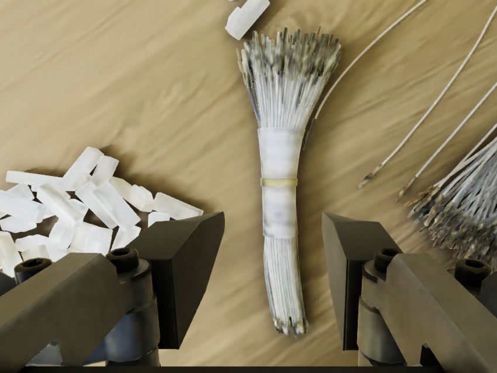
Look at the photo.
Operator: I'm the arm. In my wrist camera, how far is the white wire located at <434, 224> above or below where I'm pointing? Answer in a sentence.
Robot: The white wire located at <434, 224> is 2.0cm down.
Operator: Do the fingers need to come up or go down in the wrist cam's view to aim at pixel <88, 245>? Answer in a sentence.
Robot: It has to go down to point at pixel <88, 245>.
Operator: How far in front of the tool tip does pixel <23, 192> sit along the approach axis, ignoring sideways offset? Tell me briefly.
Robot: Looks like 6.2cm.
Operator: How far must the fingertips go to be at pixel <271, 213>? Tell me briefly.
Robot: 4.7cm away.
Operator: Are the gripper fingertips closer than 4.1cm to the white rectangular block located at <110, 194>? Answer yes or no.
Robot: no
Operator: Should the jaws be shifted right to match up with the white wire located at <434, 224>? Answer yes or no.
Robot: yes
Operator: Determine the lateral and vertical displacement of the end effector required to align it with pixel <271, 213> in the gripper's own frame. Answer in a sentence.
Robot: Aligning the claw with pixel <271, 213> in the gripper's frame takes 0.3cm left and 1.3cm down.
